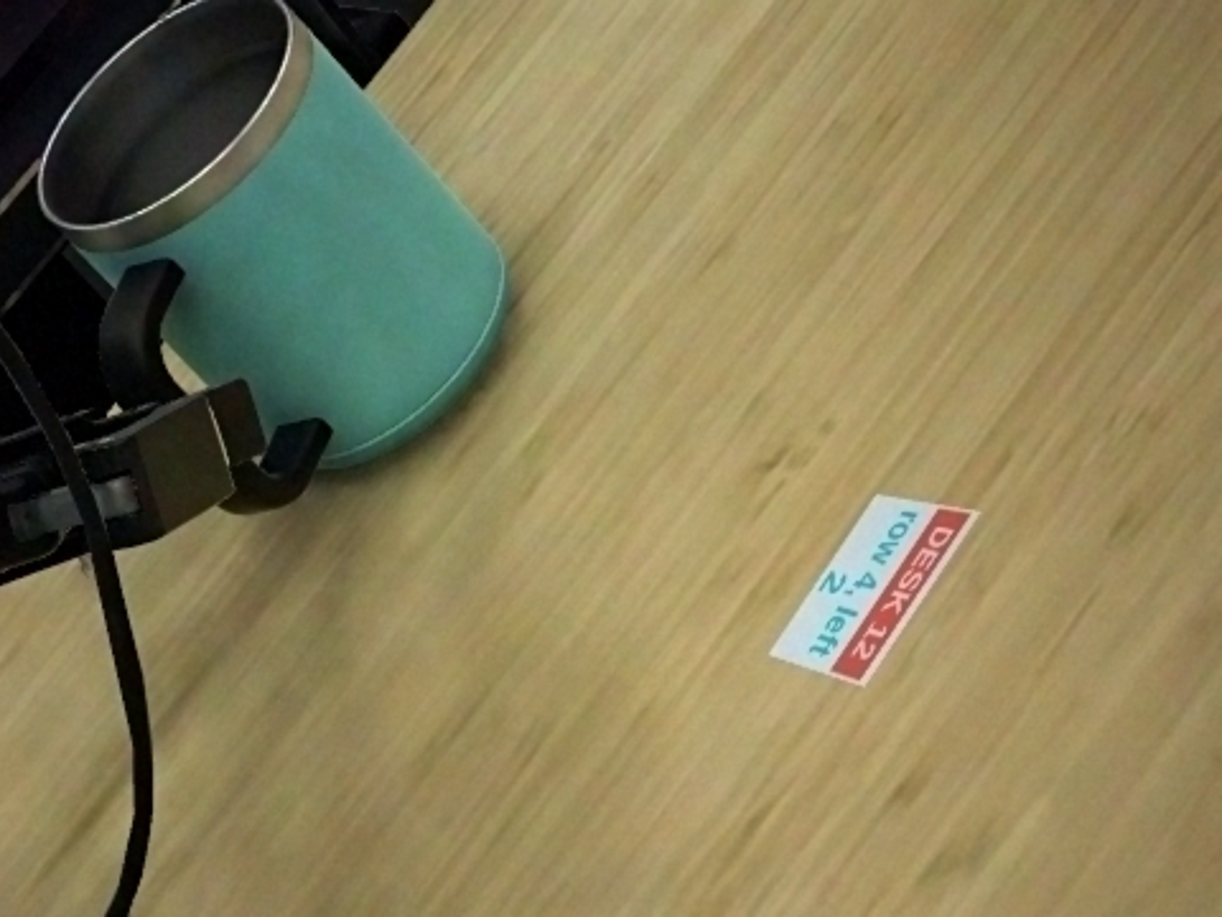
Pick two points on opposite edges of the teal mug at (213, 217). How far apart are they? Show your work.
True size: about 14.0 cm
Endpoints: (91, 78), (408, 440)
Apparent size = sqrt((408 - 91)^2 + (440 - 78)^2) = 481 px
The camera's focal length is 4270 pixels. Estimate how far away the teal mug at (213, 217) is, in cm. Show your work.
Distance = focal length * true size / apparent size = 4270 * 14.0 / 481 = 124.3 cm
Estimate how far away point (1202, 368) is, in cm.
104.3
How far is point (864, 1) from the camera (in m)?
1.233
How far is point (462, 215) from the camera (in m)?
1.227
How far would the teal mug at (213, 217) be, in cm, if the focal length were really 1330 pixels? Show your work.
Distance = focal length * true size / apparent size = 1330 * 14.0 / 481 = 38.7 cm
